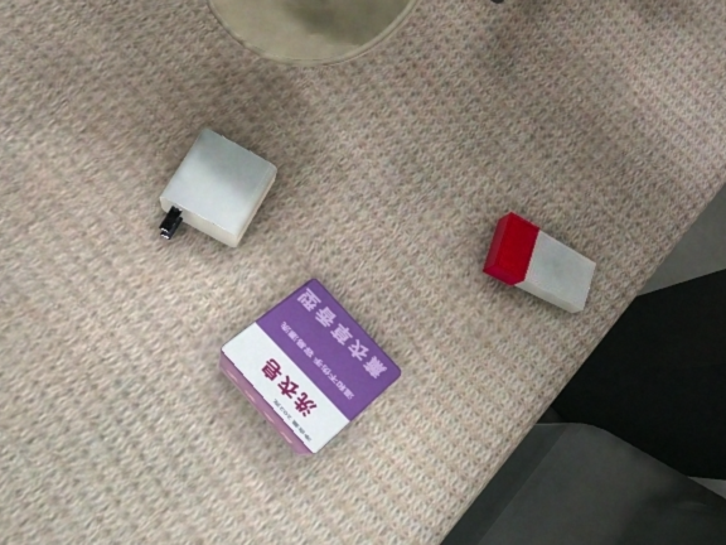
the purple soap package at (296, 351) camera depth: 0.318 m
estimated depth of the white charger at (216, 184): 0.349 m
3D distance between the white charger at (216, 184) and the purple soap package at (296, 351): 0.107 m
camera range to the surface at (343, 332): 0.326 m
